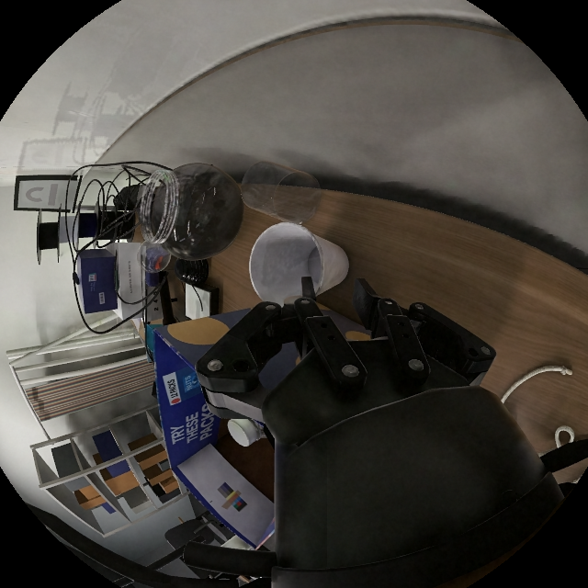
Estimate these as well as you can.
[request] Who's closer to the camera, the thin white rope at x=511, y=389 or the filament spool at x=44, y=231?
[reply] The thin white rope.
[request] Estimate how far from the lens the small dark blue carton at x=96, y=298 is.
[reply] 473 mm.
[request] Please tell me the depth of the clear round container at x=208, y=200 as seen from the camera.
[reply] 307 mm.
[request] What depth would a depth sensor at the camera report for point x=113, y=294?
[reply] 515 mm.
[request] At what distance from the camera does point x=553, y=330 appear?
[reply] 153 mm.
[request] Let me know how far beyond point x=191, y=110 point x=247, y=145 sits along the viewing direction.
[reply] 108 mm.
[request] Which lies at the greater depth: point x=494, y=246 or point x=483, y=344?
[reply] Point x=494, y=246.
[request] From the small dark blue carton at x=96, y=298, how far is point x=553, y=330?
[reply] 900 mm.
